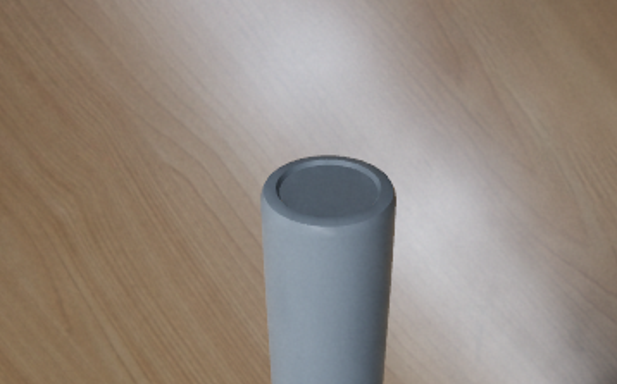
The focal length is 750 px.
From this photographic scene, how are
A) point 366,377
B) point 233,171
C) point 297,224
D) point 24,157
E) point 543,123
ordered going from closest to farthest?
point 297,224, point 366,377, point 543,123, point 233,171, point 24,157

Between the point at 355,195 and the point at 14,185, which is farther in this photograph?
the point at 14,185

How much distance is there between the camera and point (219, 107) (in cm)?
33.8

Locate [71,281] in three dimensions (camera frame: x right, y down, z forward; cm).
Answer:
(-11.5, 4.4, 36.7)

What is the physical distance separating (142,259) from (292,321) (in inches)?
9.17

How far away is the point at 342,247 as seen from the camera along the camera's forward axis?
0.125 metres

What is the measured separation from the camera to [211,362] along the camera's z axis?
1.171ft

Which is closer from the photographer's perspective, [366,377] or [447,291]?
[366,377]

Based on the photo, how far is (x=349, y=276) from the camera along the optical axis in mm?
129

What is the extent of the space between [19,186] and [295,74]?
0.147m

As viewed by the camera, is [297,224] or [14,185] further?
[14,185]

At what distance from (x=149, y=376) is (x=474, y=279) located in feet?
0.539

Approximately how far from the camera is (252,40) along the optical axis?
12.99 inches

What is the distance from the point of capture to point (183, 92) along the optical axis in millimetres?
340

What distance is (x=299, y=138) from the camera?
1.087ft

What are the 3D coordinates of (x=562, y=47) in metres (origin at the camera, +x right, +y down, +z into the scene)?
(0.103, -0.059, 0.301)

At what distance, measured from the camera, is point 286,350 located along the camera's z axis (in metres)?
0.142

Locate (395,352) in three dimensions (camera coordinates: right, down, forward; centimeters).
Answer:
(3.9, 7.3, 33.5)

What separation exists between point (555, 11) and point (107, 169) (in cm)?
21.0

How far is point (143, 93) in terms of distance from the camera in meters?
0.345

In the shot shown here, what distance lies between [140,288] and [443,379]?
0.149m

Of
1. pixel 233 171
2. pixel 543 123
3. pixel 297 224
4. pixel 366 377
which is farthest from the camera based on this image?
pixel 233 171

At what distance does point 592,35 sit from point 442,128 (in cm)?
7.0
